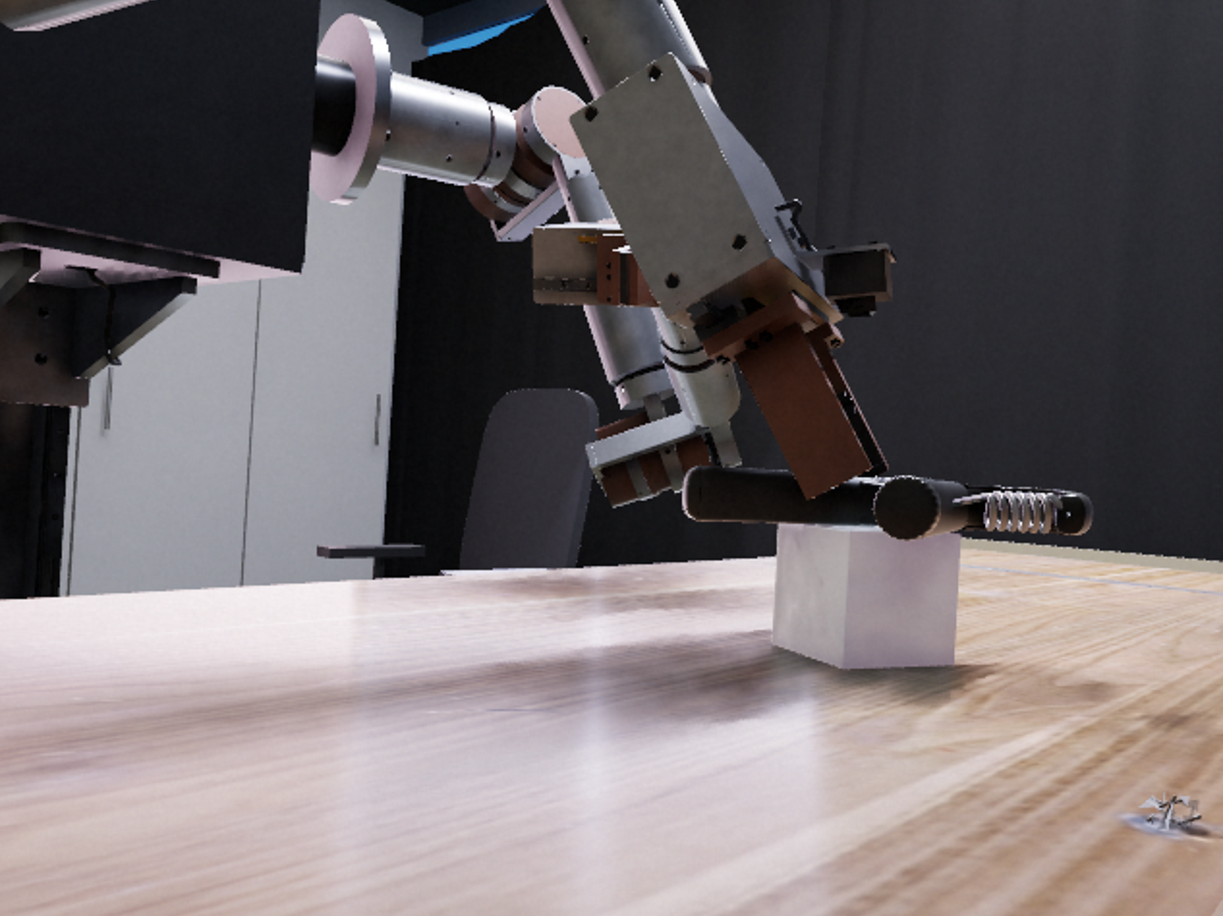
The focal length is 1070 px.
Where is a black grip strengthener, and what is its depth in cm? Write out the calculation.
Pixel: (729, 499)
Opposite edges: (682, 497), (1091, 517)
Size in the image = sqrt((1091 - 682)^2 + (517 - 497)^2) = 409 px
Real size: about 15.2 cm
Depth = focal length * real size / size in the image = 1070 * 15.2 / 409 = 39.8 cm
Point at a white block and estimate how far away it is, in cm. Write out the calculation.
Pixel: (883, 613)
Opposite edges: (775, 592), (958, 602)
Size in the image = sqrt((958 - 775)^2 + (602 - 592)^2) = 183 px
Real size: about 7.3 cm
Depth = focal length * real size / size in the image = 1070 * 7.3 / 183 = 42.7 cm
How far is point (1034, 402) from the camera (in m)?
2.25
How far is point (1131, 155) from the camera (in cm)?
212.4
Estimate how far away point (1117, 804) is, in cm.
24.6
